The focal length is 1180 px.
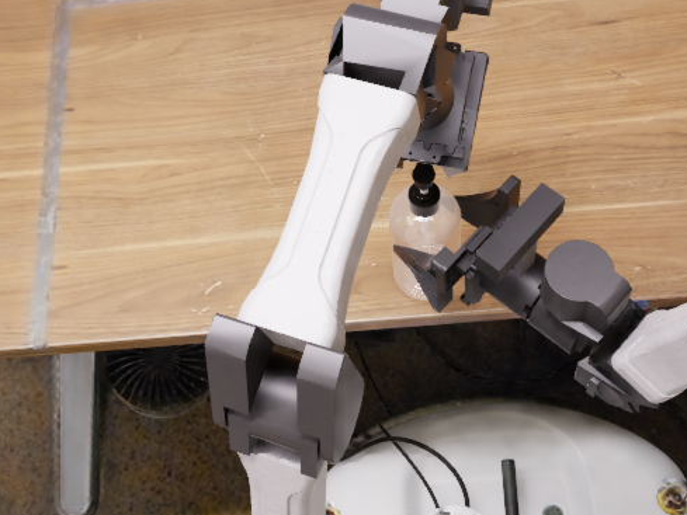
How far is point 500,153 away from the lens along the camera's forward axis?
1322 mm

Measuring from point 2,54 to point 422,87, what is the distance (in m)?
0.798

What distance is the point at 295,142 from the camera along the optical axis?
1.349 meters

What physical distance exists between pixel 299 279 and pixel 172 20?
2.519 ft

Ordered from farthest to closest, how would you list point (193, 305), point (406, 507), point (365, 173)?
point (406, 507) → point (193, 305) → point (365, 173)

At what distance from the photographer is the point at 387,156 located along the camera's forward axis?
0.787 m

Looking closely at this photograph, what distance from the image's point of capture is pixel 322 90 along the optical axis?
0.795 meters

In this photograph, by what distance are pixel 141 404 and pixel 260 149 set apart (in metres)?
0.880

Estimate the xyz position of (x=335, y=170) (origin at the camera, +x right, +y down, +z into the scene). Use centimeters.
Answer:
(-0.6, -5.7, 77.6)

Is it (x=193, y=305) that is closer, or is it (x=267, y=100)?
(x=193, y=305)

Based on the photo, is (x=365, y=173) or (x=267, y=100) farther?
(x=267, y=100)

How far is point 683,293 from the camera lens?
123.3cm

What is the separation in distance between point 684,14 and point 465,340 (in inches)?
35.68

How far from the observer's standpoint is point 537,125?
1334 millimetres

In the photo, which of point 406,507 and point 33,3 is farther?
point 406,507

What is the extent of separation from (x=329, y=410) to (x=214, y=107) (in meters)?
0.694

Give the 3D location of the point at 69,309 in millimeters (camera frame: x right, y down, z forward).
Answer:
(-298, 57, 1278)

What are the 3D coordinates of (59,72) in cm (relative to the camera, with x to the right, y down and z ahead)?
(-34.3, -22.4, 141.8)

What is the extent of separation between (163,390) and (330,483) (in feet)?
1.673

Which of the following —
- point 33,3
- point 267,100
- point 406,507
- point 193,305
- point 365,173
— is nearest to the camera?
point 365,173

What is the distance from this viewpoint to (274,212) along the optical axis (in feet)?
4.302

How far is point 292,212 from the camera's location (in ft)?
2.543

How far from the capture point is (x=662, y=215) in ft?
4.180
